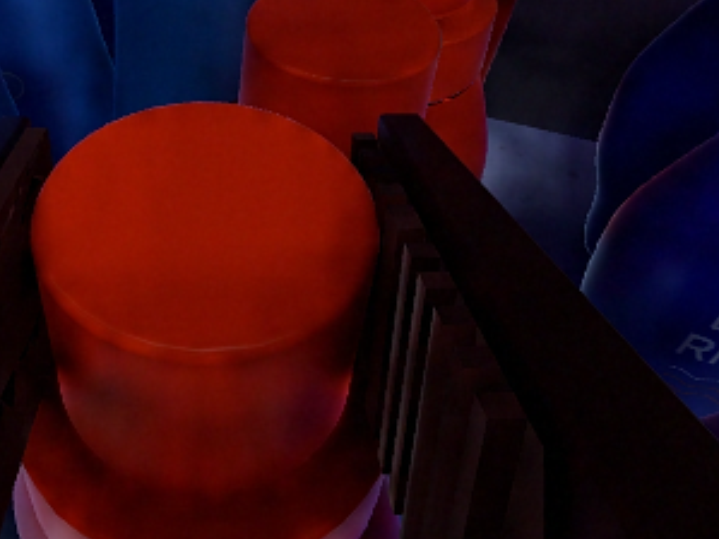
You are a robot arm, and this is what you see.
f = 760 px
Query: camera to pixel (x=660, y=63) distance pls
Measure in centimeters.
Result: 25.4 centimeters
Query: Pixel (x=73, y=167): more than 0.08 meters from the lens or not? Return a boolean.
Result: false
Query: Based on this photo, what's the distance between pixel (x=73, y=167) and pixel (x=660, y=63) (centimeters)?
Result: 23.2 centimeters
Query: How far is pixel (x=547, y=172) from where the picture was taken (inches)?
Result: 13.9 inches
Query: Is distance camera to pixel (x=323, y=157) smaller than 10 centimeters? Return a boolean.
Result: true
